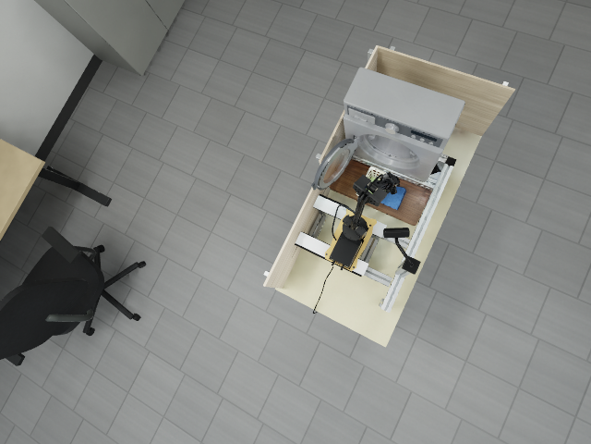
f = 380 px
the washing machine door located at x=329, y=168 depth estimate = 144 centimetres
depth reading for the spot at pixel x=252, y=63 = 288 centimetres
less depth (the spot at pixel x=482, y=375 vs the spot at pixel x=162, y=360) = The spot at pixel x=482, y=375
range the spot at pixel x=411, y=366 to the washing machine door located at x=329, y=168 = 147 centimetres
